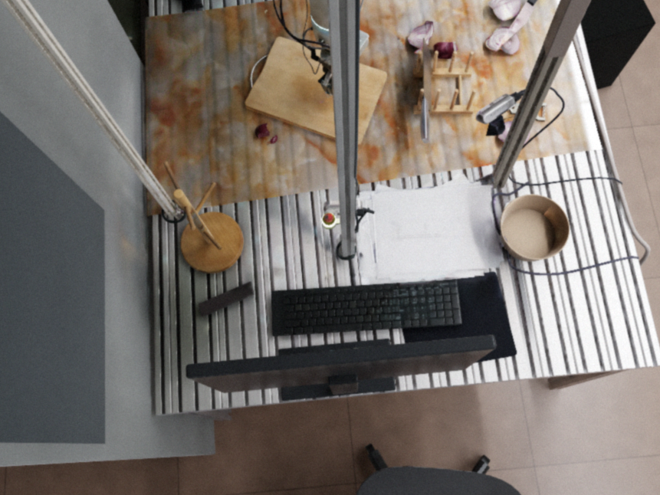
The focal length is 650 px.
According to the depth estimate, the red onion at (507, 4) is 1.79 m from the camera.
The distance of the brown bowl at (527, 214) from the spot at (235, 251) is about 0.74 m.
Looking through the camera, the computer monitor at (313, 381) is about 1.36 m away.
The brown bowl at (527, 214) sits 1.64 m from the camera.
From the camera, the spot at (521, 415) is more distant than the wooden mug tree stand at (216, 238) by 0.59 m.
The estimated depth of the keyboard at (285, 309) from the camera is 1.58 m.
